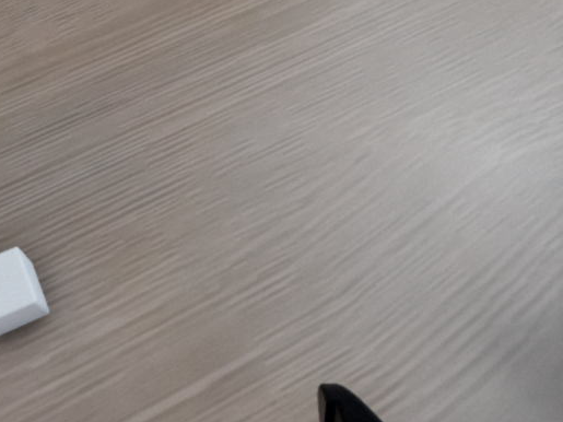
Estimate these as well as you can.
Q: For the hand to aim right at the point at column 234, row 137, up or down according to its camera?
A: up
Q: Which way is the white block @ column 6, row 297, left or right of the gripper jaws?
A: left
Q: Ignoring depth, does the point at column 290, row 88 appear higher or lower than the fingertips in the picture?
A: Higher.
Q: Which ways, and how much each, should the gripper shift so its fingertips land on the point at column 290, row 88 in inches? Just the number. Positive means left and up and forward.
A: -0.9, +1.0, +5.5
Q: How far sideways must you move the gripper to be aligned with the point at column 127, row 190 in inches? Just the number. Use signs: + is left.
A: +1.5
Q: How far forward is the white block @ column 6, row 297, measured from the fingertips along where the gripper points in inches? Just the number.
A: 2.4
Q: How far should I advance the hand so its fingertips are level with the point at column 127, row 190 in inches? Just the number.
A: 4.2
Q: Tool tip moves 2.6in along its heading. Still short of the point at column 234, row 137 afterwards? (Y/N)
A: Y.
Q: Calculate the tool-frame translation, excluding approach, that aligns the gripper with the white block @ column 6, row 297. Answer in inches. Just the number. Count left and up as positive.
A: +2.7, -0.8
